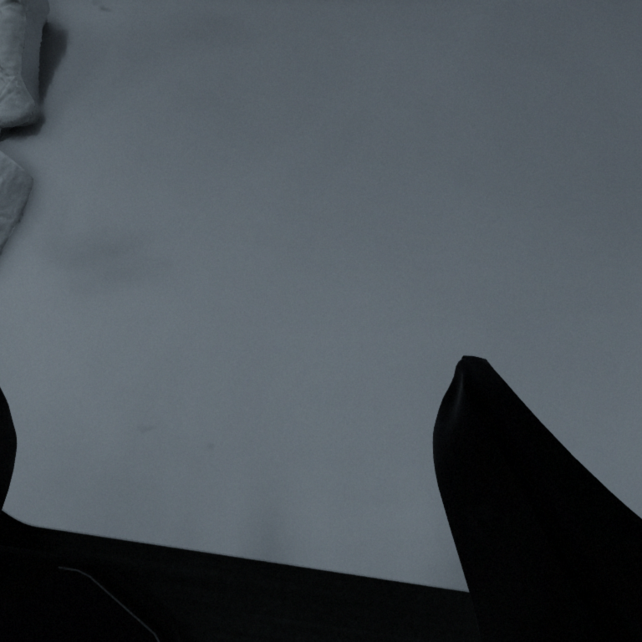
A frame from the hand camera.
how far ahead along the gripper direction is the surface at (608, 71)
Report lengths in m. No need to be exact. ~0.33m.
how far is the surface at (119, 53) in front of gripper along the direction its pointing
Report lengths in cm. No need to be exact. ~32cm.
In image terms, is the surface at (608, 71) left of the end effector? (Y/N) N.
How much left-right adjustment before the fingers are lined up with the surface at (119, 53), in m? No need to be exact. Left: 0.08m.
